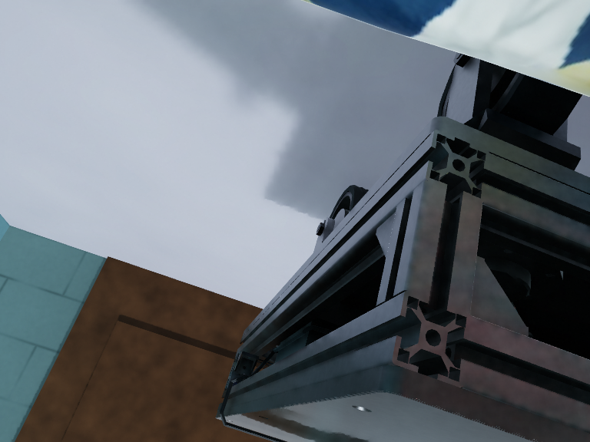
Operator: Please tell me the depth of the point at (194, 371) as seen from the camera. Answer in centimeters.
Robot: It's roughly 150.3 cm from the lens.
Operator: Depth to the point at (199, 362), please. Answer in centimeters.
Robot: 151.6 cm or so.
Operator: Determine the additional camera distance of the point at (70, 332) over the point at (482, 128). Answer in centimeters.
Robot: 114.5 cm more distance.
Operator: How far away does the point at (378, 390) sit from the point where this was shot? Answer in centimeters.
Robot: Somewhere near 18.1 cm.
Operator: What's the camera's distance to the point at (536, 87)? Answer in centimeters.
Robot: It's about 33.0 cm away.
